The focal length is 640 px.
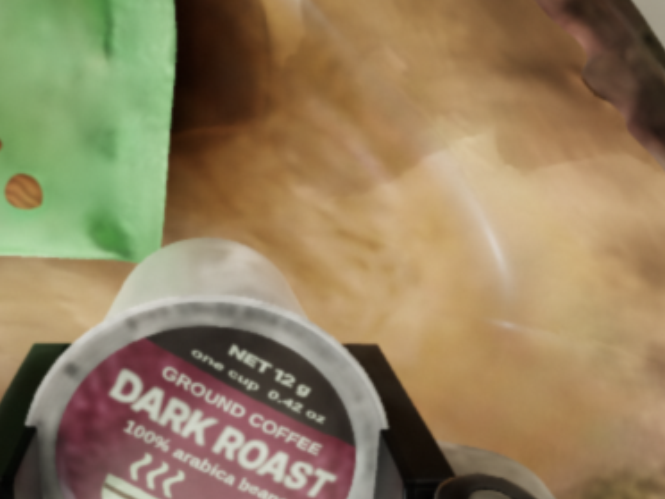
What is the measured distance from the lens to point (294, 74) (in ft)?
0.461

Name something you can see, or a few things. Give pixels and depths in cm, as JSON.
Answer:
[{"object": "coffee pod", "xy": [236, 431], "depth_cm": 8.3}]

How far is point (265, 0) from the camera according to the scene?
13.3cm

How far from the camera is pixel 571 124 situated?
4.95 inches

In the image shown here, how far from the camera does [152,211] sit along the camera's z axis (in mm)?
125

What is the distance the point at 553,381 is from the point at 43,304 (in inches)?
4.70

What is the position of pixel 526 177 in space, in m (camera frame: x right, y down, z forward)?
(0.038, -0.015, 0.142)

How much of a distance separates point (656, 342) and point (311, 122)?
81 mm

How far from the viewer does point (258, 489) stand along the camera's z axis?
86 millimetres

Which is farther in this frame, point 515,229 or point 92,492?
point 515,229

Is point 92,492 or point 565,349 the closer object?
point 92,492

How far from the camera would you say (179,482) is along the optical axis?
84 mm

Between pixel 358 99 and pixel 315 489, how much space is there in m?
0.086

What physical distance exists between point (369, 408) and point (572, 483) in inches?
3.30

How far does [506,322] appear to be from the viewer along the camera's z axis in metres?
0.162

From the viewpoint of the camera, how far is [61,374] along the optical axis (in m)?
0.077

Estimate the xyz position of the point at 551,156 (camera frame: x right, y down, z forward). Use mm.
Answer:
(41, -18, 135)
